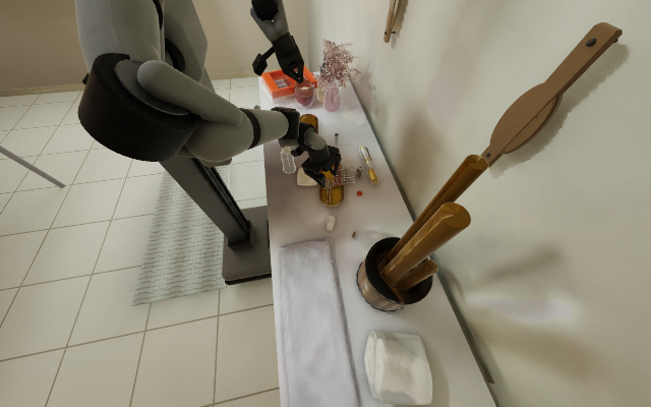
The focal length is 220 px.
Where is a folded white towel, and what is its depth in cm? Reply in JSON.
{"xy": [401, 353], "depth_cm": 49.0}
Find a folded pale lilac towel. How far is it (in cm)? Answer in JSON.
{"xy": [317, 355], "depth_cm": 52.5}
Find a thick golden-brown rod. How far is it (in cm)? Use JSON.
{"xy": [442, 226], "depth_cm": 26.8}
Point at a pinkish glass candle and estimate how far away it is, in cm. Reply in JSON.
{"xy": [307, 96], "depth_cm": 99.0}
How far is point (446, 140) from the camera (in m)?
0.555
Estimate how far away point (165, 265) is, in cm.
147.8
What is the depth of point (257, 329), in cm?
130.2
